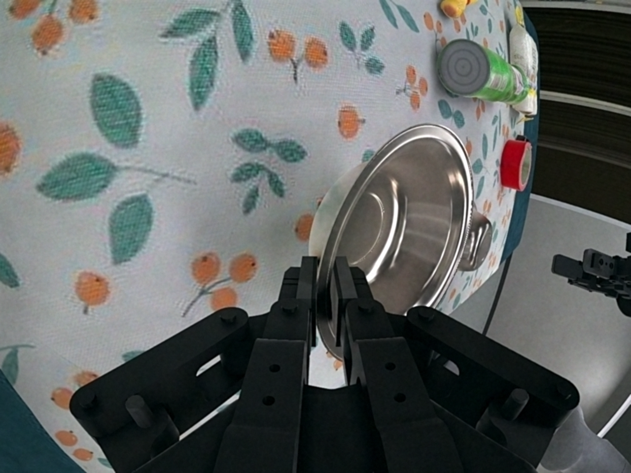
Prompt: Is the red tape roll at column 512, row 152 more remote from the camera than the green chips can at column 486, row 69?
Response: Yes

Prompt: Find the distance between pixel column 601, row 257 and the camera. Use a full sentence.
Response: The image puts pixel column 601, row 257 at a depth of 17.1 cm.

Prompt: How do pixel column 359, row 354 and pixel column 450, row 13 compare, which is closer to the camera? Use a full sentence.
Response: Pixel column 359, row 354 and pixel column 450, row 13 differ in depth, and the closer of them is pixel column 359, row 354.

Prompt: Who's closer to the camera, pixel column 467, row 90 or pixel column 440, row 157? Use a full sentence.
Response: Comparing pixel column 467, row 90 with pixel column 440, row 157, the nearer to the camera is pixel column 440, row 157.

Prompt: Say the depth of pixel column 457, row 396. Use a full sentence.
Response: The depth of pixel column 457, row 396 is 6.7 cm.

